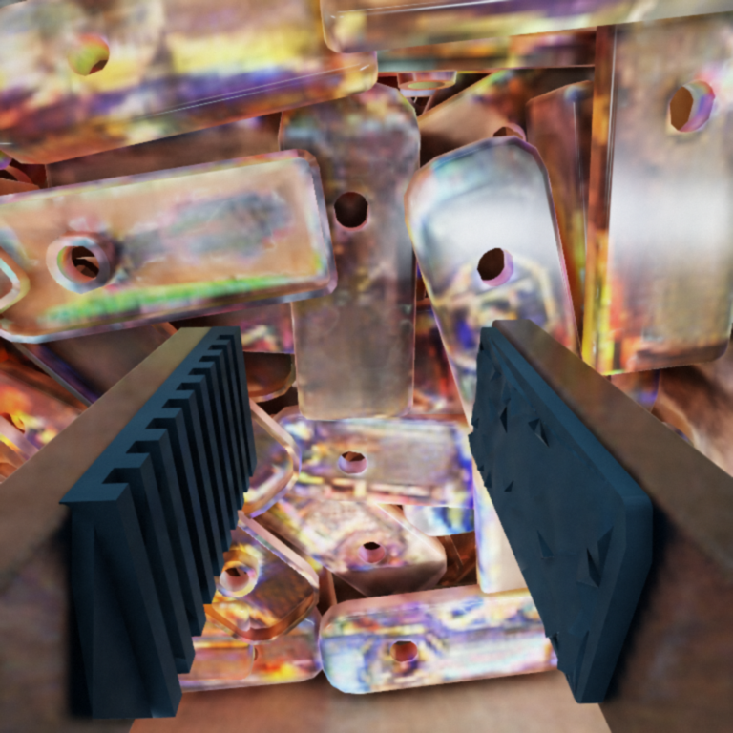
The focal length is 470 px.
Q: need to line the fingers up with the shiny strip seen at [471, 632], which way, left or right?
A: right
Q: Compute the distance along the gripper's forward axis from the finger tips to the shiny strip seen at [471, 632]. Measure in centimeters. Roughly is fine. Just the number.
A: 1
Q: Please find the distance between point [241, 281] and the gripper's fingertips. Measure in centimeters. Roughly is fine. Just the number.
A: 3
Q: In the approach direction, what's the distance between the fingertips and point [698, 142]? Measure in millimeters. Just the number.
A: 8
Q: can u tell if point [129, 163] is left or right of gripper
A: left
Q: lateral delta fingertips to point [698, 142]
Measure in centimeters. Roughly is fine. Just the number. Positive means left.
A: -5
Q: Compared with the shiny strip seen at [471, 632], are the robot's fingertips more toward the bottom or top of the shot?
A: top
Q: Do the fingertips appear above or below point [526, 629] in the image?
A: above
